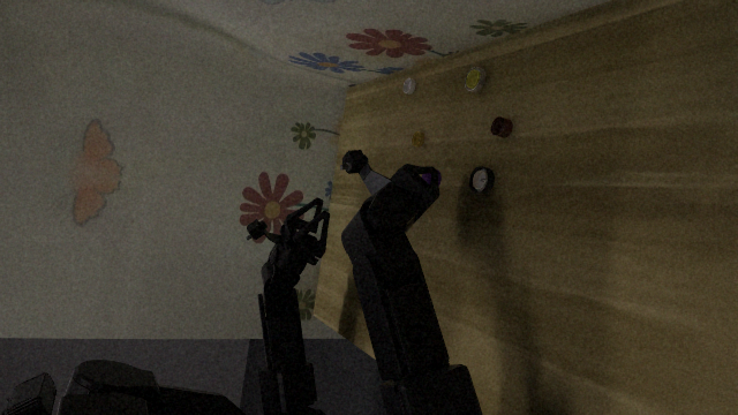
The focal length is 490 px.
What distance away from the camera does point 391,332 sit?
56.9 cm

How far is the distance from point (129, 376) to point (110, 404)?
10.9 centimetres

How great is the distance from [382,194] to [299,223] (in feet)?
1.237

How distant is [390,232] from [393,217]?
20mm

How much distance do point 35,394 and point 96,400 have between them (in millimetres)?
163

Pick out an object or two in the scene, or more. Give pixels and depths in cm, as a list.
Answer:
- black lid (491, 176): 74.9 cm

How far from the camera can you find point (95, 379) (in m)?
0.773

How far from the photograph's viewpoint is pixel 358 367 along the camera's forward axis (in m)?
2.557

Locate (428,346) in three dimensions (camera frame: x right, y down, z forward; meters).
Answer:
(0.070, 0.163, 0.580)

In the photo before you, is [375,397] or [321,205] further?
[375,397]

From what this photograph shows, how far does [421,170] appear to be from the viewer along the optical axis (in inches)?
29.00

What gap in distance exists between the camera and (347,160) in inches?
28.03

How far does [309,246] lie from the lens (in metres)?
0.928

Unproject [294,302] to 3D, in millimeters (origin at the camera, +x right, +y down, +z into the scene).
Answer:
(-152, 195, 1010)

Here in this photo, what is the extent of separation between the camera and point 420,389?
1.728ft

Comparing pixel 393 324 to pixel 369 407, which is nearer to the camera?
pixel 393 324

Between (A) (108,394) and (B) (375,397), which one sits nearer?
(A) (108,394)

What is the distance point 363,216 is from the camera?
2.040 feet
